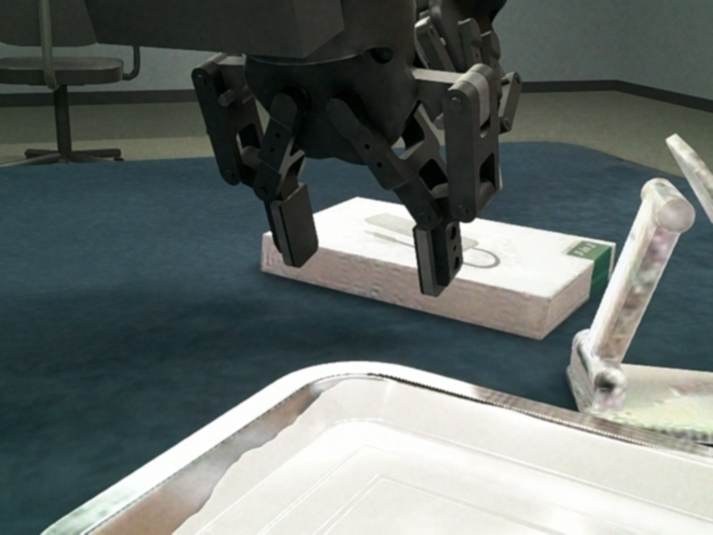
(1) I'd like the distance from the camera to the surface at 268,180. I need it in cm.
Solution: I'd say 41.9 centimeters.
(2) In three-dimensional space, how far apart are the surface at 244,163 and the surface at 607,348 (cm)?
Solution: I'd say 18.6 centimeters.
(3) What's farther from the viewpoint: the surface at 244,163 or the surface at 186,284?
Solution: The surface at 186,284 is the farther one.
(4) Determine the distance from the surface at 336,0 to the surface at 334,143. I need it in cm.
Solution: 9.9 centimeters or so.
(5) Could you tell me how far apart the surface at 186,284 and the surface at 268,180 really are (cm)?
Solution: My estimate is 10.5 centimeters.
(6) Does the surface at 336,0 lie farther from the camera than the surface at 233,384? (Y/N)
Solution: N.
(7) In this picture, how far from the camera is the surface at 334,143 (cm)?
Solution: The surface at 334,143 sits about 38.7 centimeters away.
